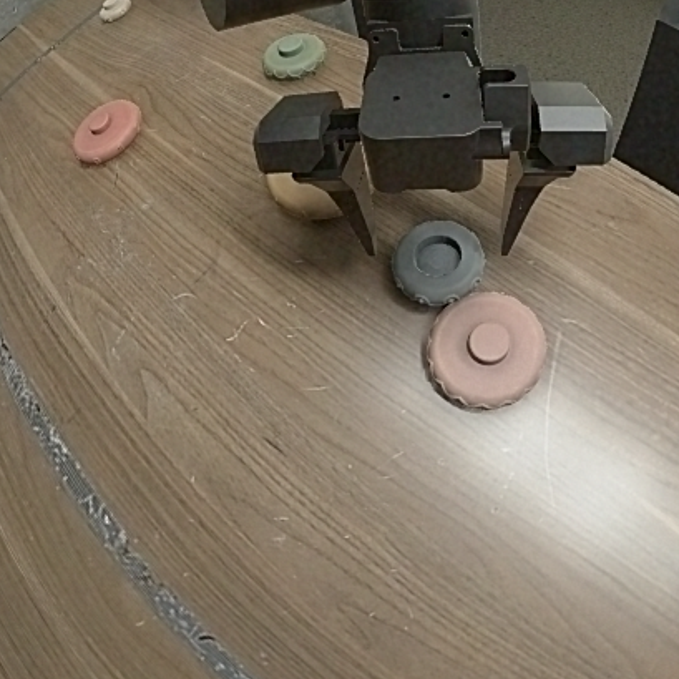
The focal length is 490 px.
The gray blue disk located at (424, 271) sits 31.7 cm from the camera.
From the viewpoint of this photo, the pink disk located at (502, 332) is 28.6 cm away.
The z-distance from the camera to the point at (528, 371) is 28.5 cm.
